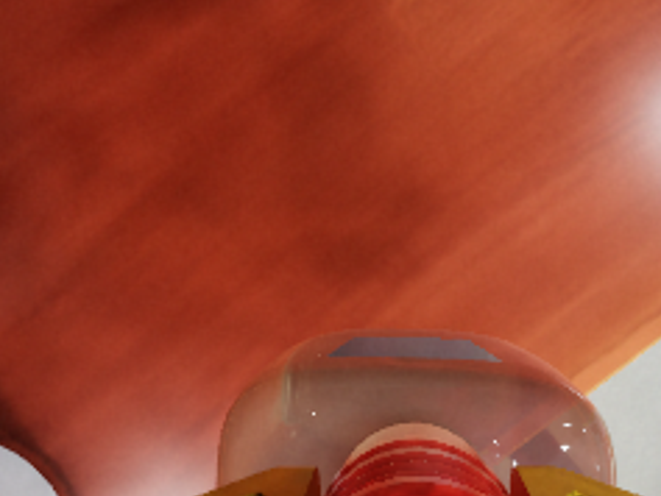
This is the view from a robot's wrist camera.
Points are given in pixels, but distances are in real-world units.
line length point [32, 118] to point [612, 399]: 1155mm.
point [96, 385] camera depth: 242mm.
relative depth point [559, 73] wrt point [556, 475]: 145mm.
point [612, 399] or point [90, 424] farther away: Point [612, 399].
